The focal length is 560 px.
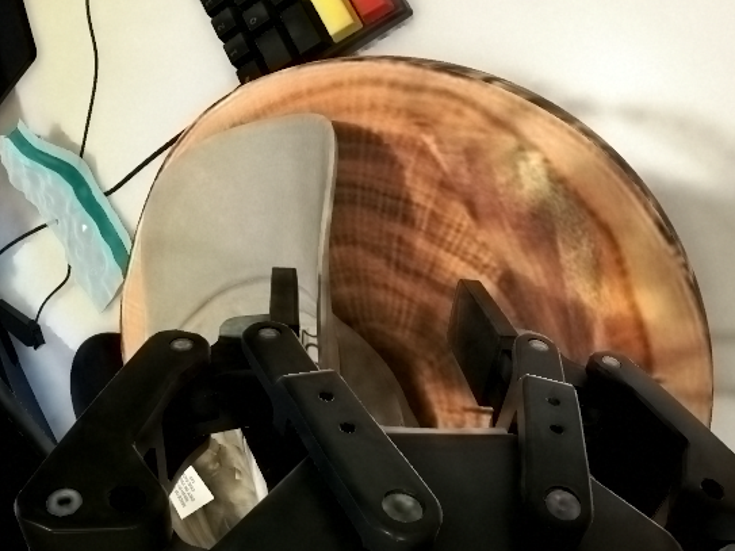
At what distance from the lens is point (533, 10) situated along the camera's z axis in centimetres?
24.8

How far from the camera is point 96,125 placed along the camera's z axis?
40.8 cm

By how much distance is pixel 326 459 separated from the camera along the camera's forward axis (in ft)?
0.263

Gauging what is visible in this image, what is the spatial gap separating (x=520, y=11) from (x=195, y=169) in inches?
6.95

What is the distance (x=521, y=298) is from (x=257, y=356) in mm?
137

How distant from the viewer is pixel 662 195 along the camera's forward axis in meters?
0.240

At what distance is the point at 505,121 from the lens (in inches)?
8.30

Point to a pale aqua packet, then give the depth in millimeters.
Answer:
(95,221), 419 millimeters

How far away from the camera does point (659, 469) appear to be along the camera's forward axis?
4.51 inches

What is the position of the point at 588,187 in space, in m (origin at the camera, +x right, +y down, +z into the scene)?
(0.084, -0.034, 0.201)

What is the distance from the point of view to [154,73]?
36.7cm

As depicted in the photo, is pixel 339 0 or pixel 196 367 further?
pixel 339 0

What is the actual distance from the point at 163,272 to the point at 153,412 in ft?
0.635

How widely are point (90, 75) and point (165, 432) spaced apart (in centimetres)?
39.1

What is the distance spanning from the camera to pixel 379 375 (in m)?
0.218

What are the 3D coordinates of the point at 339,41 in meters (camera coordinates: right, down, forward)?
(-0.012, -0.123, 0.278)

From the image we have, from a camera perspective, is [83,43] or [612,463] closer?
[612,463]

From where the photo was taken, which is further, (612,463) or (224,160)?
(224,160)
